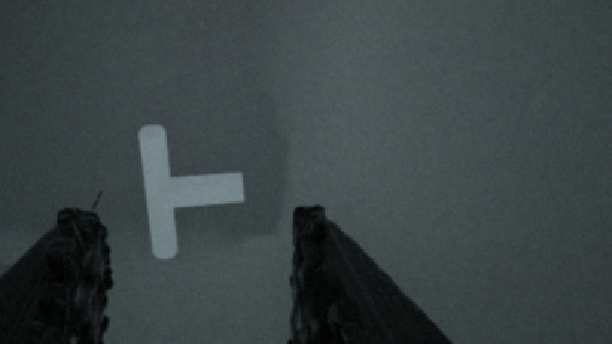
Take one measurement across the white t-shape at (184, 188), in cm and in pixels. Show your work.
Real size: about 1.2 cm
Opposite edges: (146, 193), (242, 181)
Size in the image = sqrt((242 - 146)^2 + (193 - 181)^2) = 97 px
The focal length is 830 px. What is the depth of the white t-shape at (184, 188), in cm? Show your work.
Depth = focal length * real size / size in the image = 830 * 1.2 / 97 = 10.3 cm
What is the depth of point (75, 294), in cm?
7.8
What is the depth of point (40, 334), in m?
0.07
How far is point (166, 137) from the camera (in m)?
0.10
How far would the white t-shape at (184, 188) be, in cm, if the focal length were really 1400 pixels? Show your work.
Depth = focal length * real size / size in the image = 1400 * 1.2 / 97 = 17.3 cm
